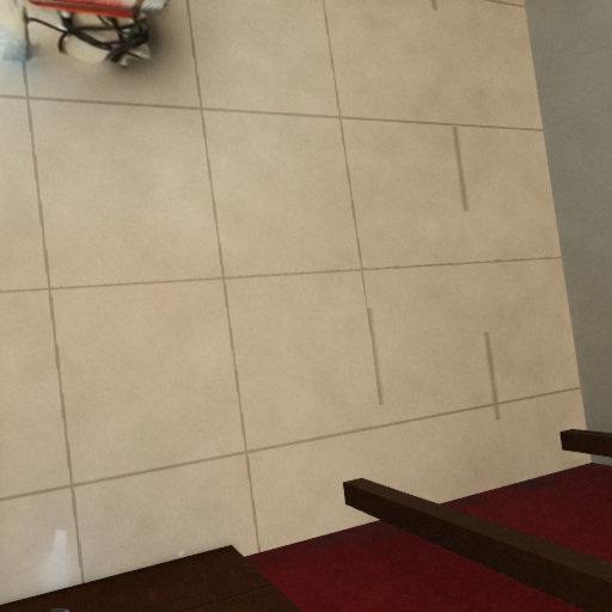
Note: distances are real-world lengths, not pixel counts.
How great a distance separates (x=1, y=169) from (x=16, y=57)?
0.667 ft

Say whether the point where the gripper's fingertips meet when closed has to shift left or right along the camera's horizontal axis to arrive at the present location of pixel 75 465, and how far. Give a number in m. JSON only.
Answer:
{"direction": "left", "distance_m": 0.397}

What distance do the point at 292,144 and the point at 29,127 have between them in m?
0.499

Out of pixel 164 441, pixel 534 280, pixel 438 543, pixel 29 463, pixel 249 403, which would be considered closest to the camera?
pixel 438 543

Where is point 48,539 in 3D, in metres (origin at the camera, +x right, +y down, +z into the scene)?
(-0.425, 0.386, 0.953)

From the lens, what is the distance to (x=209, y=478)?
107.0 cm

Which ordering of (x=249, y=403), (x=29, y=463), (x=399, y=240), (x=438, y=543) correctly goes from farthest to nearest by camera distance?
(x=399, y=240)
(x=249, y=403)
(x=29, y=463)
(x=438, y=543)

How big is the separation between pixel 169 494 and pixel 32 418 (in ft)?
0.881

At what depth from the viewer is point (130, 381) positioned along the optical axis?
1.032 m

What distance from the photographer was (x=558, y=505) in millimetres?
1165

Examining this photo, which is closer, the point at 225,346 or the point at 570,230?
the point at 225,346

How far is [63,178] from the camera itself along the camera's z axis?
3.353 feet

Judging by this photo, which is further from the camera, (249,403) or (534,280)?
(534,280)

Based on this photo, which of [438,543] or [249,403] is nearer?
[438,543]

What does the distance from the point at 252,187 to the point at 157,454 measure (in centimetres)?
54.8

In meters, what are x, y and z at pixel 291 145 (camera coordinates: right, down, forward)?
(-0.031, -0.337, 1.211)

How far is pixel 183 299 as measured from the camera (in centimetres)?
108.6

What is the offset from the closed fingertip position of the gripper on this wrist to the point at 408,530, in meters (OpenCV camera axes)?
(0.166, 0.318, 0.869)

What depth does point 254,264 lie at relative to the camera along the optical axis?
3.773 feet

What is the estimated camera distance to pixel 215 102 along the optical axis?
1153 mm

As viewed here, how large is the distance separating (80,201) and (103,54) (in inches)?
11.25

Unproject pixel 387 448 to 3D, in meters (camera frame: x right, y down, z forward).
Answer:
(0.174, 0.304, 1.229)

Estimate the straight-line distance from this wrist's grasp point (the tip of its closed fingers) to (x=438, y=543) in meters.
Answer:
0.876

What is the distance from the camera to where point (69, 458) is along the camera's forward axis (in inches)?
38.54

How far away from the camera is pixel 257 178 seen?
1.172m

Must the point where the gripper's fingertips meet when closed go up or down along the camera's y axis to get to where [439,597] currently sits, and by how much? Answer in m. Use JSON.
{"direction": "down", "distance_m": 0.360}

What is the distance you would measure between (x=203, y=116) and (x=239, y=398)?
1.830ft
